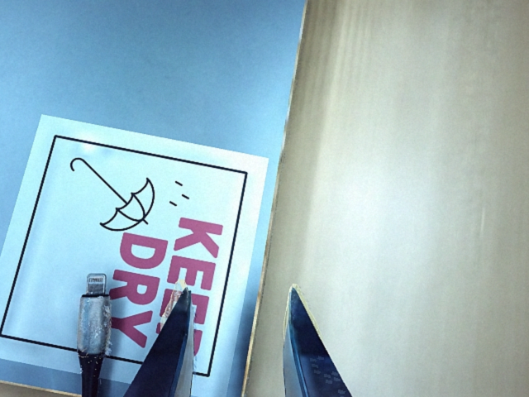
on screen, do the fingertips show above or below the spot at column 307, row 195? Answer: below
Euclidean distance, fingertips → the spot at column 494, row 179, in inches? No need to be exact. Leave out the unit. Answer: 5
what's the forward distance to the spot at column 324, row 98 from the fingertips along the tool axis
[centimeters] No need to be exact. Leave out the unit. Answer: 10
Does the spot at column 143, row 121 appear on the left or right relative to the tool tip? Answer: left
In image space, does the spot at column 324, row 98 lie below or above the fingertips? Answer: above
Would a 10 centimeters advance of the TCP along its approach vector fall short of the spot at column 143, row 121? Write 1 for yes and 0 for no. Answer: 0
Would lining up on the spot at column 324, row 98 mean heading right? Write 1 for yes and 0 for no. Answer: 1
